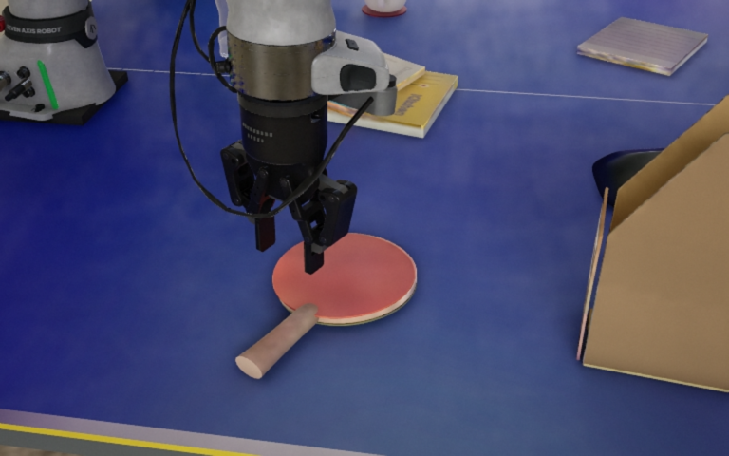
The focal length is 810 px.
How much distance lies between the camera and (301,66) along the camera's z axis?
2.063 feet

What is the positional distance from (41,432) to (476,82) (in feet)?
2.864

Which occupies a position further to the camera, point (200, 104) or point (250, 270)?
point (200, 104)

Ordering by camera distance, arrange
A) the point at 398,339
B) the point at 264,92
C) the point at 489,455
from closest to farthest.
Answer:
the point at 264,92
the point at 489,455
the point at 398,339

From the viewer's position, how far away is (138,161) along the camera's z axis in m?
1.109

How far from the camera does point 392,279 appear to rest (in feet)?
2.823

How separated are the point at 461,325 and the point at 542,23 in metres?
0.917

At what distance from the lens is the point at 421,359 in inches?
30.71

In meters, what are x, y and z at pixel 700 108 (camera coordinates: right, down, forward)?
(0.515, -0.183, 1.239)

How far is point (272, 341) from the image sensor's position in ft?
2.521

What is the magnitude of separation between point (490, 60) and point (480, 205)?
18.81 inches

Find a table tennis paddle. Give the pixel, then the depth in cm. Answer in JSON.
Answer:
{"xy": [389, 274], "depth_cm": 86.9}

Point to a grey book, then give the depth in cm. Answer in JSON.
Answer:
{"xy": [663, 46], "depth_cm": 141.5}

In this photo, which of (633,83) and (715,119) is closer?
(715,119)

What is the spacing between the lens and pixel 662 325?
0.723m

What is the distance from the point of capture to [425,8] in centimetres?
163.2

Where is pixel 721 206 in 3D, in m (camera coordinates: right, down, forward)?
(0.287, -0.017, 0.647)

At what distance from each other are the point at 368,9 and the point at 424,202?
2.396ft

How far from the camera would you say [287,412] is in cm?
72.4
